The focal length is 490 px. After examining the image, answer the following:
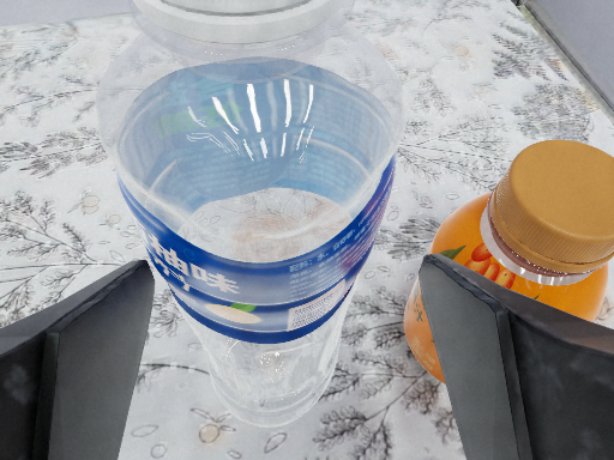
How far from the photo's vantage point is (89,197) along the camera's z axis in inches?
11.36

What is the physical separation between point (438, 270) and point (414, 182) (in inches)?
6.65

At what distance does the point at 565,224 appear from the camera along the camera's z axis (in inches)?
5.50

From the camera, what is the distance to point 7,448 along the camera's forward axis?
82mm

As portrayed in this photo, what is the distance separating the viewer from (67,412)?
0.097m

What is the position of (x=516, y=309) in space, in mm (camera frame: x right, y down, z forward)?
(44, 17, 102)

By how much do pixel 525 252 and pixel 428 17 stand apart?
0.995 feet

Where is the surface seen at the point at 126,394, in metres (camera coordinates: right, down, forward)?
(-0.048, 0.044, 0.130)

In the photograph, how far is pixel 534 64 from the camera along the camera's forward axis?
0.364 metres

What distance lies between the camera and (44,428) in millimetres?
90

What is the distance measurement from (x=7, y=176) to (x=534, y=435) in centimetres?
31.1

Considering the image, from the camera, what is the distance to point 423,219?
11.16 inches

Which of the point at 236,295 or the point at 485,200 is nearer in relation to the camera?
the point at 236,295

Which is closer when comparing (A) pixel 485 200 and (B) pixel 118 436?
(B) pixel 118 436

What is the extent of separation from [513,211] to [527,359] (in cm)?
6.5

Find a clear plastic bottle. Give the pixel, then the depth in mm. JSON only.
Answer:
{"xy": [284, 170], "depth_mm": 72}

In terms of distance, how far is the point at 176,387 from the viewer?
0.228 m

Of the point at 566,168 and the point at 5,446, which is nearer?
the point at 5,446
